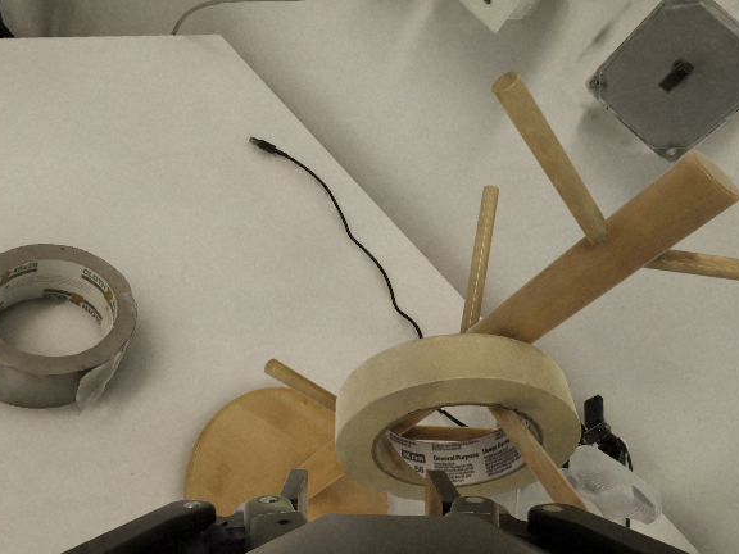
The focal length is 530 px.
I'd like the distance from the camera to the wooden holder located at column 626, row 230. No need to be exact. Tell me briefly.
8 inches or so.
Tell me which of the spot at pixel column 186, row 416 and the black cable located at column 259, row 145 is more distant from the lens. Tell me briefly.
Probably the black cable located at column 259, row 145.
Is the grey duct tape roll located at column 112, row 299 or is the spot at pixel column 513, row 357 the farther one from the camera? Reply in plain English.
Looks like the grey duct tape roll located at column 112, row 299.
what depth is the spot at pixel column 113, row 254 at
No need to be exact. Tell me briefly.
About 18 inches.
The spot at pixel column 169, row 527 — depth? No need to be exact. Answer in a sentence.
The spot at pixel column 169, row 527 sits about 5 inches away.
How far back from the lens is the spot at pixel column 10, row 389? No need to be exact. Tell me briefly.
About 13 inches.
